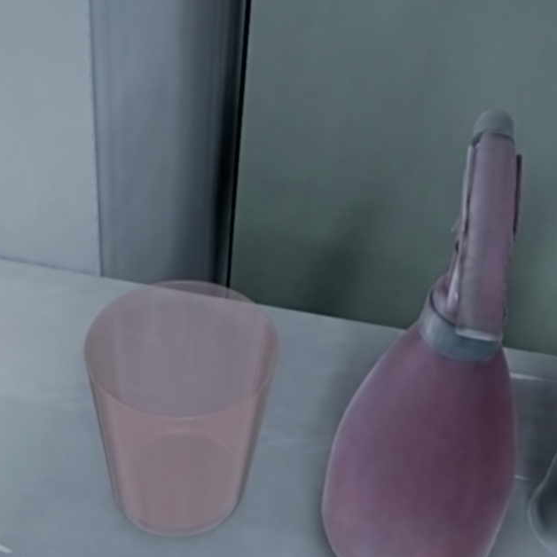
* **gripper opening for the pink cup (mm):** 74
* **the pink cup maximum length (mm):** 112
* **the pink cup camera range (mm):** 448
